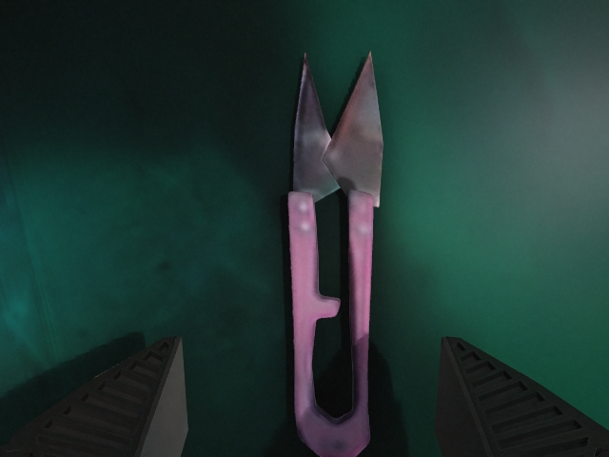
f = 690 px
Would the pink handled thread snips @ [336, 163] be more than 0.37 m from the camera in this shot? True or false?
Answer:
False
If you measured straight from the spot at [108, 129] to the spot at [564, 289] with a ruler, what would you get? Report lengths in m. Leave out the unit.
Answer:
0.149
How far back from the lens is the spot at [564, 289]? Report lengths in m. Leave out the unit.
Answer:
0.211
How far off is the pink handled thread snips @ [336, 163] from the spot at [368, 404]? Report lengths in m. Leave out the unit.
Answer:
0.075
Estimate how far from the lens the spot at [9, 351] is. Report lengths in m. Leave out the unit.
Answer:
0.215
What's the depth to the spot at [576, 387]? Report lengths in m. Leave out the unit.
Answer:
0.212
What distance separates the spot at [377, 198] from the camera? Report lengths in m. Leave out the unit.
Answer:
0.206
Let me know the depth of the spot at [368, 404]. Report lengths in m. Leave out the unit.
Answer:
0.213
